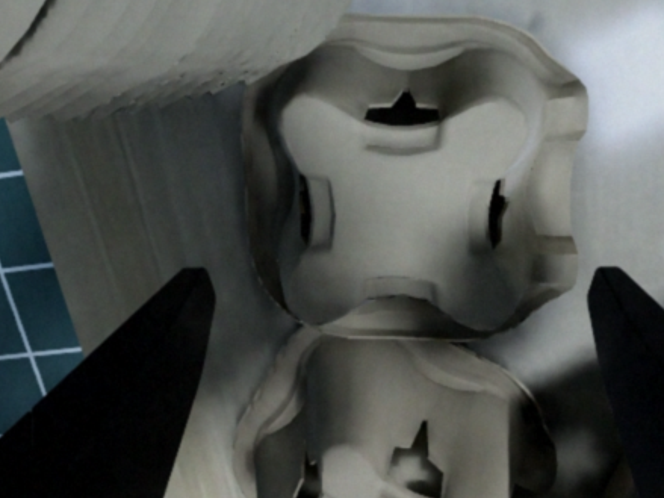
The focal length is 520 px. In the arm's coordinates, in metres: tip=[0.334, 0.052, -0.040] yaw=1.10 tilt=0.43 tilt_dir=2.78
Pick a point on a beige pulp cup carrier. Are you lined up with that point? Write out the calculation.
Beige pulp cup carrier: at (431, 258)
Going straight down, the gripper lands at: (407, 236)
Gap right in the picture ≈ 0.006 m
Gap up in the picture ≈ -0.006 m
Picture right, in the arm's axes = (cos(yaw), sin(yaw)) = (cos(1.10), sin(1.10)) = (0.454, 0.891)
Picture up, in the arm's axes = (-sin(yaw), cos(yaw)) = (-0.891, 0.454)
Move = gap right × picture right + gap up × picture up = 0.006 × (0.454, 0.891) + (-0.006) × (-0.891, 0.454) = (0.008, 0.003) m
Target = tip + move = (0.334, 0.052) + (0.008, 0.003) = (0.342, 0.055) m
Length of the move = √(0.008² + 0.003²) = 0.009 m
Lined up (within 0.02 m)? 0.009 < 0.02, so yes
